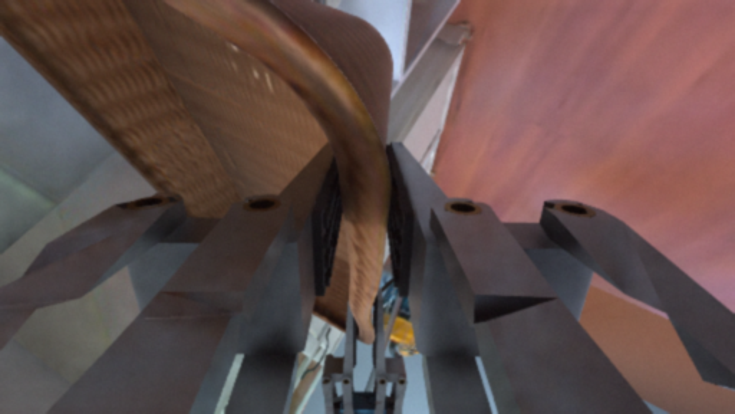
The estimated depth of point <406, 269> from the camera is 7.1 centimeters.
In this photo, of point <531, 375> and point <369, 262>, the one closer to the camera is point <531, 375>.
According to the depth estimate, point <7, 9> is 17.2 centimeters from the camera.
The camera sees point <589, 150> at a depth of 120.9 centimeters.
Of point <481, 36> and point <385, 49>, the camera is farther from point <481, 36>.
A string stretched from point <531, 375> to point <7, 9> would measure 27.2 centimeters.
